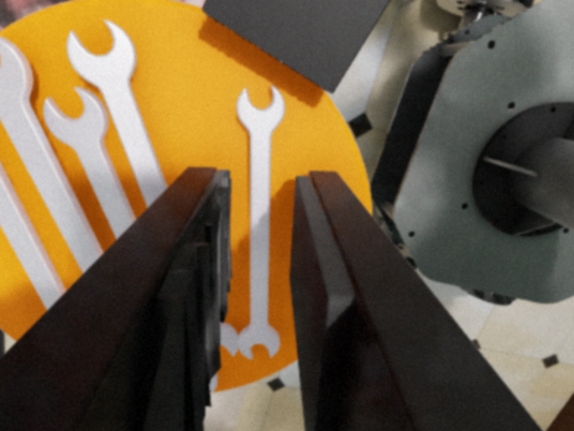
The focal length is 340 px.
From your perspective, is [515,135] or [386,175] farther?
[386,175]

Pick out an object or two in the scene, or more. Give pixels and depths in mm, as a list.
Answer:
- silver spanner (259,299): 94 mm

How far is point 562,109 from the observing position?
1.922ft

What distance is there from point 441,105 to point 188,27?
60.3 centimetres

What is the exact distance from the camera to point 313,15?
0.06m

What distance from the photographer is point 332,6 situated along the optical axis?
0.06 metres

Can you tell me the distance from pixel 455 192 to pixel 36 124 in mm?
681

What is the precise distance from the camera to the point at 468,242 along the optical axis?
2.252ft

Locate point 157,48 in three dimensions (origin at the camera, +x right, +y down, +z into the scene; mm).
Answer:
(-27, -35, 70)

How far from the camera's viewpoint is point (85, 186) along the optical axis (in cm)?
8.2

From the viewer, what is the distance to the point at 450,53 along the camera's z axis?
65.8 centimetres

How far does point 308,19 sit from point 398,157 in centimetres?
76.1

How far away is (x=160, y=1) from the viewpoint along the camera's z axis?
0.07 m

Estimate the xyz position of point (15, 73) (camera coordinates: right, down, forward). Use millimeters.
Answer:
(-54, -28, 66)

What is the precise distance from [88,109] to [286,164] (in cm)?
4.5

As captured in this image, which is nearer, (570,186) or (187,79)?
(187,79)

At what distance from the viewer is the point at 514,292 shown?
0.74 m

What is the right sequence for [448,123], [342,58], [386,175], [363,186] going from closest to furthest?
1. [342,58]
2. [363,186]
3. [448,123]
4. [386,175]
